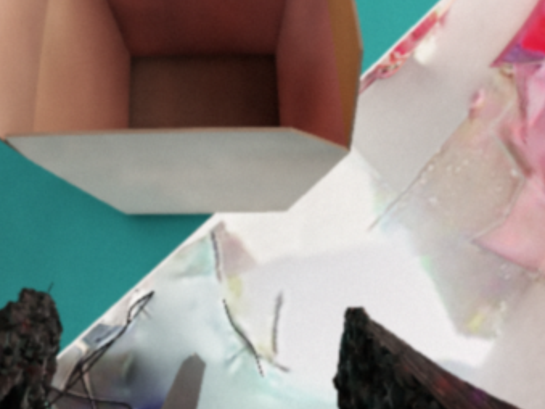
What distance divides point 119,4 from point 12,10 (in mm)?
195

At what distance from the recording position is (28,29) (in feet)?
0.590

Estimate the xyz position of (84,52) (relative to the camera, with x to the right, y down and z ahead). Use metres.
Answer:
(-0.125, -0.101, 0.275)

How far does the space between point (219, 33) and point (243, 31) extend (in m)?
0.023

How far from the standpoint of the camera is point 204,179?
0.259 m

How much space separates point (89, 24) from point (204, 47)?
15.9cm

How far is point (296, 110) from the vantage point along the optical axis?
1.108ft

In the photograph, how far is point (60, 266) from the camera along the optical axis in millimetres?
404

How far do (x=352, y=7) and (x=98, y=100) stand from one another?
0.699 ft

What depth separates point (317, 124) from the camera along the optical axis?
26.7cm

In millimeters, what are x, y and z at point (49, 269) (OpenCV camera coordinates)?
(-213, 66, 402)

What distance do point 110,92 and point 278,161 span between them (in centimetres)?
20.0

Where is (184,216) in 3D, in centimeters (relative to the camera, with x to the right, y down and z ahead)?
(-8.2, 1.2, 42.3)

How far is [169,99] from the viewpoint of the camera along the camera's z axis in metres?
0.432

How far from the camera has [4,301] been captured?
0.393m

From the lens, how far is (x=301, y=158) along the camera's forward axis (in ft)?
0.709

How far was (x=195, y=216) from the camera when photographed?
0.424 m
